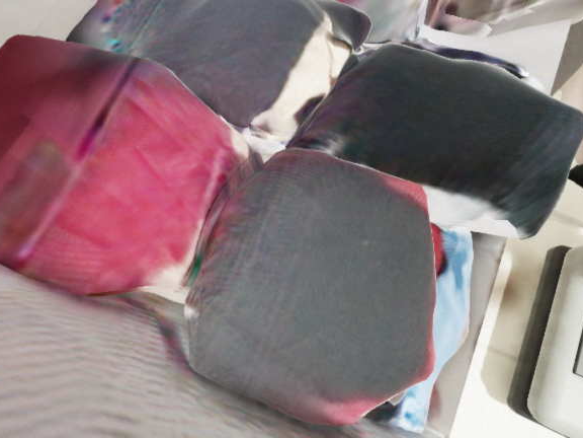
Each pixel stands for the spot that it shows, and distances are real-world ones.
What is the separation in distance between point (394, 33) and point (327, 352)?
30.3 centimetres

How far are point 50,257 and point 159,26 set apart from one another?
185 millimetres

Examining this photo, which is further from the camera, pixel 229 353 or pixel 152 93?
pixel 152 93

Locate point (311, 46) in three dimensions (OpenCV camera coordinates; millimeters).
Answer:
(12, -115, 205)

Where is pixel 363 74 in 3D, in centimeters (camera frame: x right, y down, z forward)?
(4.9, -10.0, 21.5)

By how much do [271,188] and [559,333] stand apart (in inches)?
39.49

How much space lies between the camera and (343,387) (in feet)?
0.390

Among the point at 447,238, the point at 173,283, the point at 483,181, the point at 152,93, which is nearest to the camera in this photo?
the point at 173,283

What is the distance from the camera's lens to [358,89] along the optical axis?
210mm

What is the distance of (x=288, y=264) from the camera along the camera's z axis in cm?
13.2

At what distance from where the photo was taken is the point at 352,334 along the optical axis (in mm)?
125

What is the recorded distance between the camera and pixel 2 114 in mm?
161

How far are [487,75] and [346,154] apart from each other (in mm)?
97

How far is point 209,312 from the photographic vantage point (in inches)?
4.85

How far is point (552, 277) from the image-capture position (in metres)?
0.930

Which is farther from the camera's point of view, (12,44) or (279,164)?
(12,44)

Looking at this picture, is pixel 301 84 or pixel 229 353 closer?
pixel 229 353

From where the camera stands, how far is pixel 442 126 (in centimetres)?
19.1

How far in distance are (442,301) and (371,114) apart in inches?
5.00

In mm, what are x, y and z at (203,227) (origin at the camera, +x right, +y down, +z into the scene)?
(-46, 5, 155)

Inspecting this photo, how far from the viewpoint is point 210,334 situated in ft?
0.399

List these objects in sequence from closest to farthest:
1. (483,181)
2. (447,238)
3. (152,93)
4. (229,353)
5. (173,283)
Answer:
(229,353)
(173,283)
(152,93)
(483,181)
(447,238)

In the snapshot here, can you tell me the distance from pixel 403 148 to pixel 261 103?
0.315 feet
